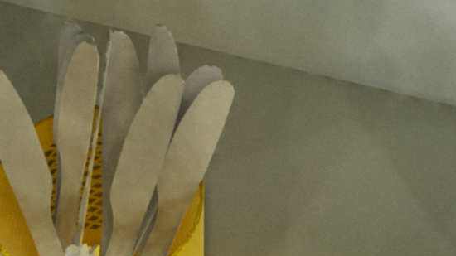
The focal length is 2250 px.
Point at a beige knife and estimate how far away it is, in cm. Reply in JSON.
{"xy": [197, 126], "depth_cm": 95.7}
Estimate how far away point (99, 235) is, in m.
1.072
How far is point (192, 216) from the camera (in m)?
1.017
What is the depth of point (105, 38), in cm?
114.5
